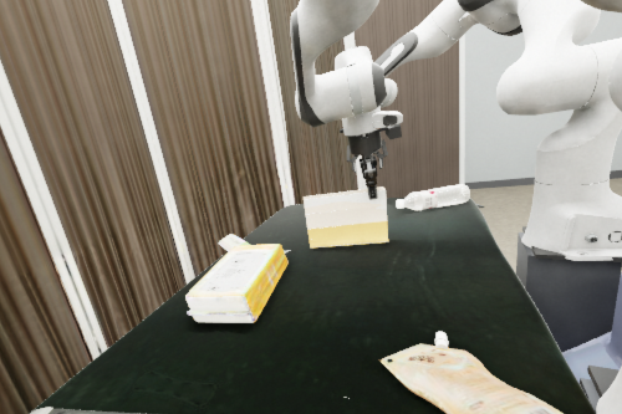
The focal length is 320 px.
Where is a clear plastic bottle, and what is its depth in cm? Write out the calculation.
Position in the image: (413, 199)
Opposite edges: (403, 203), (469, 192)
Apparent size = sqrt((469 - 403)**2 + (203 - 192)**2) = 67 px
Physical size ~ 20.9 cm
Depth = focal length * physical size / apparent size = 320 * 20.9 / 67 = 99.8 cm
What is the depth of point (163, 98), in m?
1.328
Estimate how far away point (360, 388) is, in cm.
42.1
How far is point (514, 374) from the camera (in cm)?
40.0
